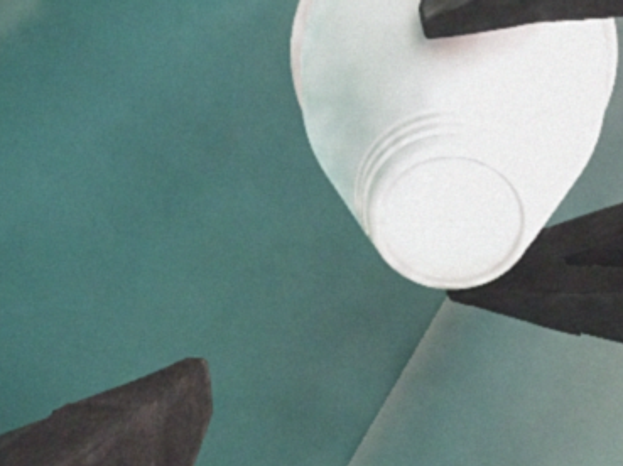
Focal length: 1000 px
distance camera to pixel (389, 227): 18.3 cm
distance camera to pixel (509, 262): 18.5 cm
alignment offset from the gripper axis to pixel (389, 227): left 0.7 cm, up 0.8 cm
pixel (509, 262) lateral position vs fingertips: right 1.5 cm
in-hand camera vertical offset from the tool axis to pixel (509, 262): up 0.1 cm
